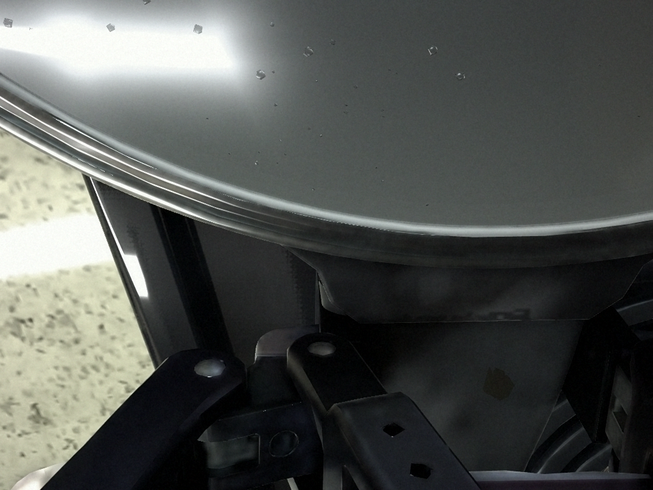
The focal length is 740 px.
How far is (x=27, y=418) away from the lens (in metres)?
0.308

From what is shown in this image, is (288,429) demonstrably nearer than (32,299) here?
Yes

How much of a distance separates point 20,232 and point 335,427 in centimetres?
20.2

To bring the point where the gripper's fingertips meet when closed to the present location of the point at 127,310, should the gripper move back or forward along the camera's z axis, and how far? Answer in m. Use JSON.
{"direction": "forward", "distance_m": 0.110}

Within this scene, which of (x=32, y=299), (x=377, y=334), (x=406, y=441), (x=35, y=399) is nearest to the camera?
(x=406, y=441)

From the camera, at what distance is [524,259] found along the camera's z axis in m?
0.123

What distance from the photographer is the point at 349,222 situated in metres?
0.119

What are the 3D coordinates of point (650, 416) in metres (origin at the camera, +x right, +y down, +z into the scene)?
(0.046, 0.024, 0.105)

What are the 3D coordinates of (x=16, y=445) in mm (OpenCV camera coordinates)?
(-132, 85, 314)

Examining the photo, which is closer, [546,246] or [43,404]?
[546,246]

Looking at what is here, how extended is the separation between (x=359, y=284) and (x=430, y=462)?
0.158ft

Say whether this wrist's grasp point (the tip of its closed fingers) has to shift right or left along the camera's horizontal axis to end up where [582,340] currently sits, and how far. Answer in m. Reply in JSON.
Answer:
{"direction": "right", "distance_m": 0.023}

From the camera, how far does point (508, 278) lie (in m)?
0.134

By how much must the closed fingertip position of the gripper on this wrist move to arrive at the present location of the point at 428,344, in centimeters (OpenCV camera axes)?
(-0.8, 0.7, -3.1)

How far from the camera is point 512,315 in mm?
137

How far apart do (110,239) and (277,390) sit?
3.91 inches

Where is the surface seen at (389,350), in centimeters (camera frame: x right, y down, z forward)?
(1.2, 2.0, 14.2)

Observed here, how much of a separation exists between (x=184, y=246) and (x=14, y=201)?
86 mm

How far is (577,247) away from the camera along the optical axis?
0.123m

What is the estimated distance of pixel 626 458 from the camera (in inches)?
4.62

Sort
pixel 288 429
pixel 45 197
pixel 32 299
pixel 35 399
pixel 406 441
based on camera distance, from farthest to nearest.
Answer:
pixel 35 399 > pixel 32 299 > pixel 45 197 > pixel 288 429 > pixel 406 441

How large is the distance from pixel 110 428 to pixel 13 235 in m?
0.187

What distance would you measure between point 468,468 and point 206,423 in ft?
0.225

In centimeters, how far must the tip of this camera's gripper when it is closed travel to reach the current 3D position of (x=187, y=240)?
8.0

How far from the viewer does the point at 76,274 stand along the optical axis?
0.901 ft

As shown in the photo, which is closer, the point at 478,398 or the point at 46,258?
the point at 478,398

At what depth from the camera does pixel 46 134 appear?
11.1 cm
